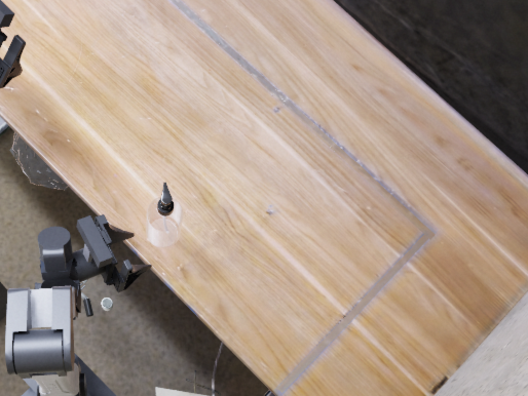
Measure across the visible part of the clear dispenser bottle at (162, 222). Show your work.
True size ≈ 6.7 cm
Edges: (146, 221), (181, 224)
Size in pixels = sqrt((181 - 146)^2 + (224 - 221)^2) = 35 px
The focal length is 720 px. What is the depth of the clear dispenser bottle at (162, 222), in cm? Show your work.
Distance from the camera = focal length * true size / size in pixels = 720 * 6.7 / 35 = 137.8 cm
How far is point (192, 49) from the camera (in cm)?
158.6
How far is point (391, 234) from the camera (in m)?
1.513
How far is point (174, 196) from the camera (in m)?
1.501
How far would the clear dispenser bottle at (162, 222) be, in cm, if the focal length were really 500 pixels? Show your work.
Distance from the camera = focal length * true size / size in pixels = 500 * 6.7 / 35 = 95.7 cm
